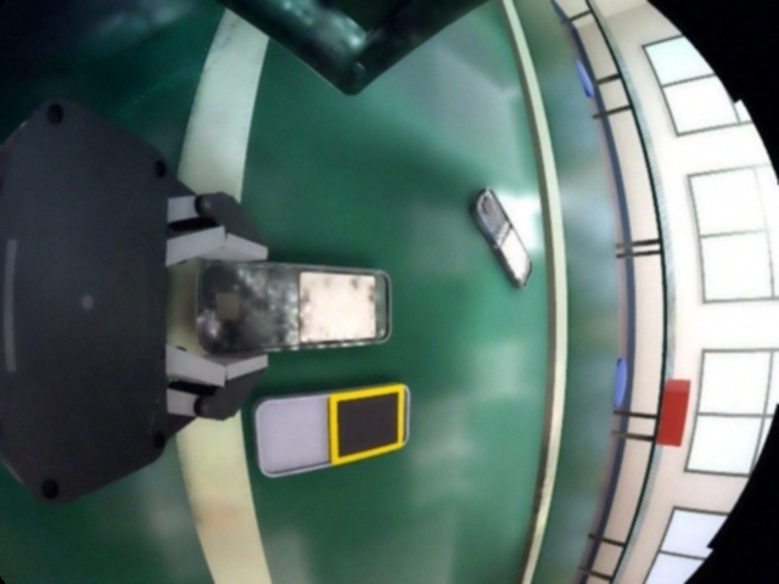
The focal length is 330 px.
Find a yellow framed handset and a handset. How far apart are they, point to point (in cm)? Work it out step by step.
Yellow framed handset: at (275, 420), depth ~ 17.8 cm
Handset: at (240, 304), depth ~ 15.9 cm
Gap in the image plane ~ 7.0 cm
Depth gap = 17.8 - 15.9 = 1.9 cm
Total distance = sqrt(gap in the image plane**2 + depth gap**2) = sqrt(7.0**2 + 1.9**2) = 7.3 cm
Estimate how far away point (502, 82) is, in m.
0.39
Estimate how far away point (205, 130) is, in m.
0.16
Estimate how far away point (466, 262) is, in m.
0.30
